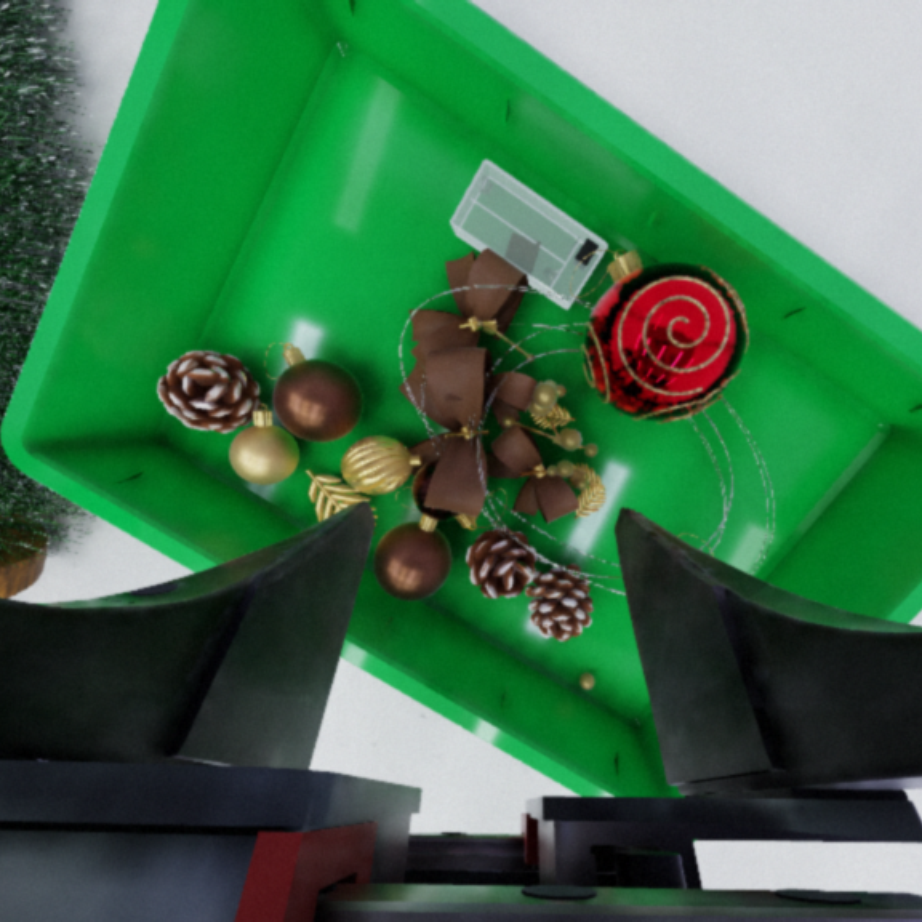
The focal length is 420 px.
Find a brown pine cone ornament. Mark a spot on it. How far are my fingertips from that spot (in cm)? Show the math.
Where the fingertips would meet: at (496, 500), depth ≈ 14.3 cm
Brown pine cone ornament: at (229, 400), depth ≈ 19.5 cm
Forward = object depth - fingertip depth = 19.5 - 14.3 = 5.2 cm
Right of the fingertips ≈ -12.7 cm
Down from the fingertips ≈ -4.2 cm
Distance = √(forward² + right² + down²) = √(5.2² + (-12.7)² + (-4.2)²) = 14.4 cm
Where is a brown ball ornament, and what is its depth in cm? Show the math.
Pixel: (306, 410)
Edges: (297, 436), (331, 361)
Size in pixels = √((331 - 297)² + (436 - 361)²) = 82 px
True size ≈ 3.8 cm
Depth = focal length · true size / size in pixels = 420 · 3.8 / 82 = 19.5 cm
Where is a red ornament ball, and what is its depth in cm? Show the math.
Pixel: (677, 344)
Edges: (647, 420), (682, 262)
Size in pixels = √((682 - 647)² + (420 - 262)²) = 162 px
True size ≈ 5.9 cm
Depth = focal length · true size / size in pixels = 420 · 5.9 / 162 = 15.3 cm
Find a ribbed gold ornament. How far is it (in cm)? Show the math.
Pixel: (373, 458)
Edges: (354, 487), (400, 441)
Size in pixels = √((400 - 354)² + (487 - 441)²) = 65 px
True size ≈ 3.1 cm
Depth = focal length · true size / size in pixels = 420 · 3.1 / 65 = 20.0 cm
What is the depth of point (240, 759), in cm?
7.9
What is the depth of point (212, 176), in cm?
17.8
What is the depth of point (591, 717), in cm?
23.7
